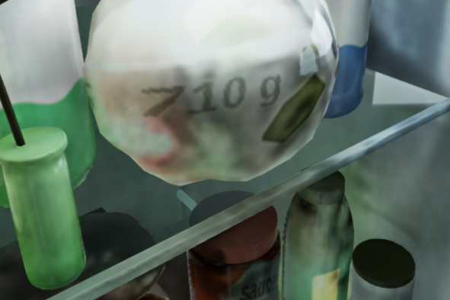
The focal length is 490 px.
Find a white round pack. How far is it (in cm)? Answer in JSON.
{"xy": [223, 98], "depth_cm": 20.2}
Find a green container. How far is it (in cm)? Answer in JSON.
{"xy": [44, 212], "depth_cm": 18.8}
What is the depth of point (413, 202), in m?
0.429
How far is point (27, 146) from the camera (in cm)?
18.5
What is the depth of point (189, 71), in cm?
20.0
